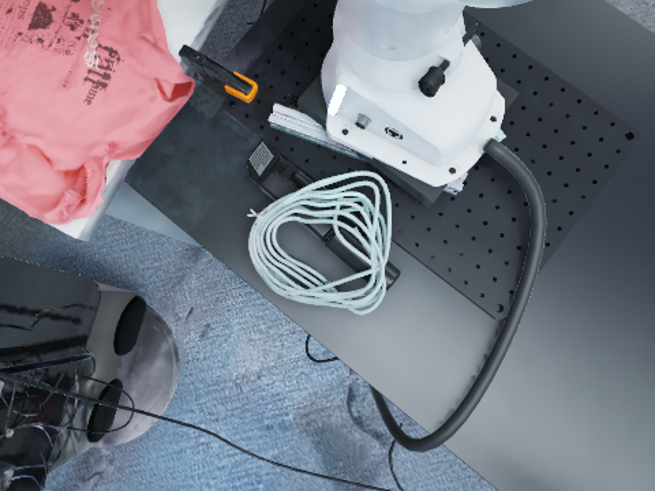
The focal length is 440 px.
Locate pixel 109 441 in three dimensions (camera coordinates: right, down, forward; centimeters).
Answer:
(-63.2, 56.7, 124.6)

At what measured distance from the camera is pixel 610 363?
56.3 cm

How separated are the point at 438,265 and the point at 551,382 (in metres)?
0.199

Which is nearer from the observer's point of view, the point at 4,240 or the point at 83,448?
the point at 83,448

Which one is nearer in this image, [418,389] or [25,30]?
[418,389]

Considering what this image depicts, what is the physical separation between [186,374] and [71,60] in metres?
0.939

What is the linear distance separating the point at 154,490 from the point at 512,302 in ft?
3.947

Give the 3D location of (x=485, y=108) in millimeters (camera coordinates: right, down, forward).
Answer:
(166, -145, 476)

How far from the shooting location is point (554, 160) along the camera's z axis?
578 millimetres

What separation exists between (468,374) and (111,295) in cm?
88.8

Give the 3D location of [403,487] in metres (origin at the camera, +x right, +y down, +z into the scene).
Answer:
(0.215, 0.695, 1.277)

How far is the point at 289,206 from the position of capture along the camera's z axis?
0.520 m

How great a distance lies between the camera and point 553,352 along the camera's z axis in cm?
56.3

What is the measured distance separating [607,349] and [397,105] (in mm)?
403

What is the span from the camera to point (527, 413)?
0.555 metres

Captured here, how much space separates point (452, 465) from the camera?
128.7 cm

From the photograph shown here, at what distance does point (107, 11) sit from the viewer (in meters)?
0.650

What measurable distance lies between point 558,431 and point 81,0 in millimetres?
897

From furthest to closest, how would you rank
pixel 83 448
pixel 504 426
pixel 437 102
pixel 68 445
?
pixel 83 448, pixel 68 445, pixel 504 426, pixel 437 102

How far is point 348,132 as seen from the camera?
0.528 metres

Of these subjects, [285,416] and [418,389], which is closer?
[418,389]

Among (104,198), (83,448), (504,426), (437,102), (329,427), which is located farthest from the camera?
(329,427)

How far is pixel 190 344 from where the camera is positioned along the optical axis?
4.314 ft
